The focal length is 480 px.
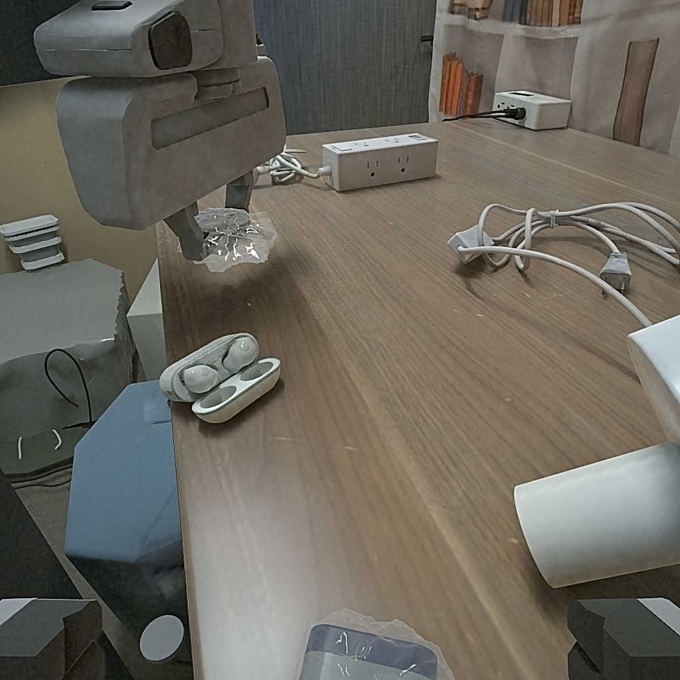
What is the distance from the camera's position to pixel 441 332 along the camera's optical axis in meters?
0.342

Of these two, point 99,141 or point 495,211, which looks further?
point 495,211

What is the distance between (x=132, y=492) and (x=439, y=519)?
672mm

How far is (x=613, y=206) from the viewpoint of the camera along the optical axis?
1.373 feet

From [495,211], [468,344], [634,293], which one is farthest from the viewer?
[495,211]

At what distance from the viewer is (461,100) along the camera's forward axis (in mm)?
1091

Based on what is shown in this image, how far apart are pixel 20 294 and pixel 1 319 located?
15.3 centimetres

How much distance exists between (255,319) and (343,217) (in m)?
0.220

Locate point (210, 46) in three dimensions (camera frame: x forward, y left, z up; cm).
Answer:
(26.6, 7.2, 16.2)

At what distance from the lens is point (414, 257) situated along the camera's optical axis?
1.454 ft

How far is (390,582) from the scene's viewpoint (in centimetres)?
19.4

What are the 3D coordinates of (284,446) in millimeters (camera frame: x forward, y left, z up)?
(255, 30, -57)

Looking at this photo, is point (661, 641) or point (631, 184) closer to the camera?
point (661, 641)

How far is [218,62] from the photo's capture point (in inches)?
10.87

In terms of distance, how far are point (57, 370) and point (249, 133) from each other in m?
1.262

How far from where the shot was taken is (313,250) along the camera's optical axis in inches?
18.13

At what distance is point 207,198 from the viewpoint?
23.33 inches
